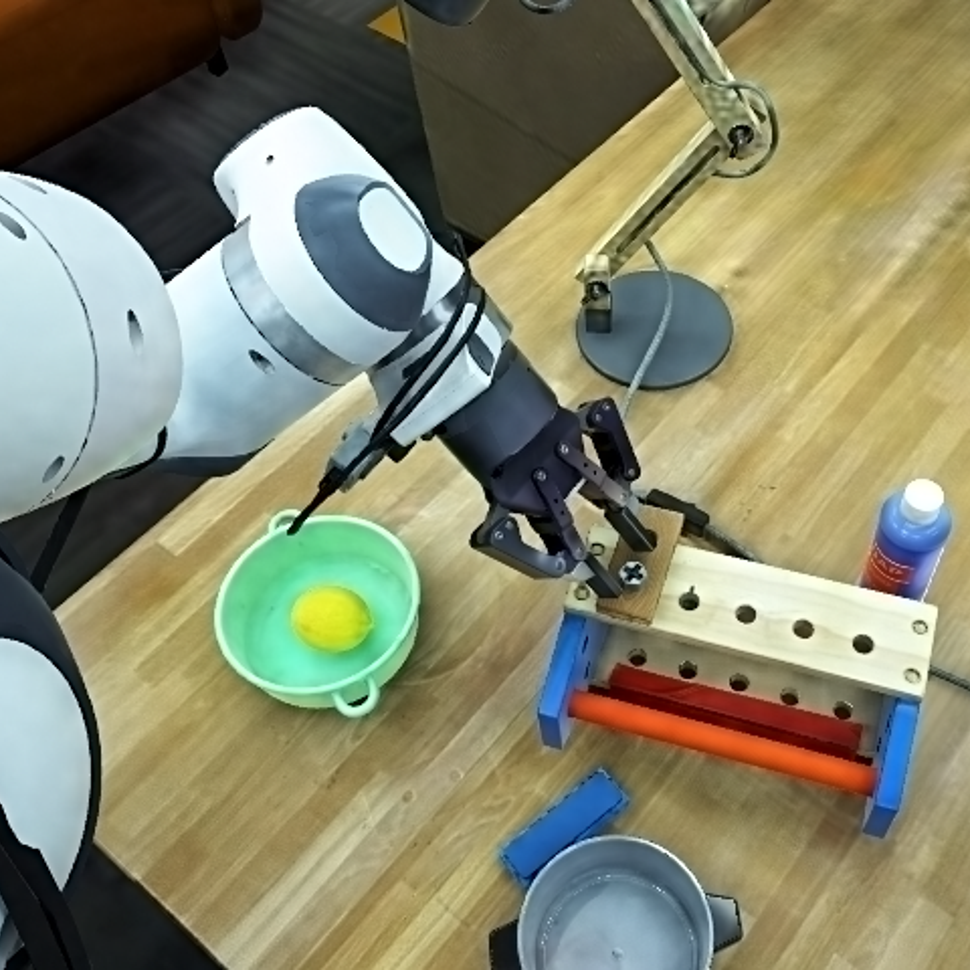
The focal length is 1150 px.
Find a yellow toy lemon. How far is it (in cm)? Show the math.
Position in the image: (338, 623)
Edge pixels: (305, 593), (356, 644)
Size in pixels = sqrt((356 - 305)^2 + (644 - 593)^2) = 72 px
Actual size ≈ 5.5 cm
Distance = focal length * actual size / size in pixels = 1150 * 5.5 / 72 = 87.8 cm
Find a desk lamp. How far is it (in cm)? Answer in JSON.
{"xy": [639, 302], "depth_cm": 110.8}
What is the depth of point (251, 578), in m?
0.91
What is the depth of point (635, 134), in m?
1.26
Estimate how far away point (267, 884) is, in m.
0.81
